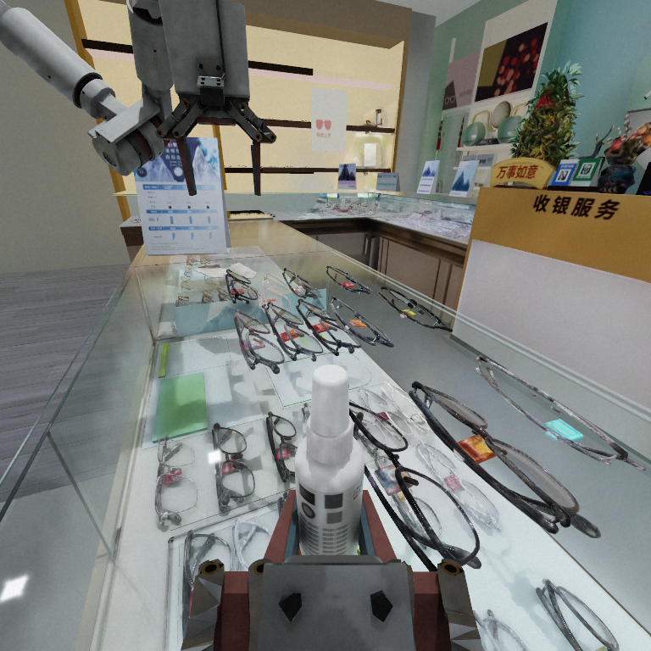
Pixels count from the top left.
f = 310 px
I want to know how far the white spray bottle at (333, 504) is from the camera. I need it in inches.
Approx. 5.3 inches
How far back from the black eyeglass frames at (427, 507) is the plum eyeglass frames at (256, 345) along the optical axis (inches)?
Approx. 6.9 inches
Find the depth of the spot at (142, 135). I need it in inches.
Approx. 20.6 inches
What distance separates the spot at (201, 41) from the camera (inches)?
Approx. 13.1 inches
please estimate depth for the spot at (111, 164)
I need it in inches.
Approx. 20.9 inches
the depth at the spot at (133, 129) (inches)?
Approx. 19.7 inches
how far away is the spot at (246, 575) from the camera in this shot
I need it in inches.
Approx. 4.5 inches
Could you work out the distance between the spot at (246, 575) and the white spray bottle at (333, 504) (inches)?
Approx. 1.6 inches
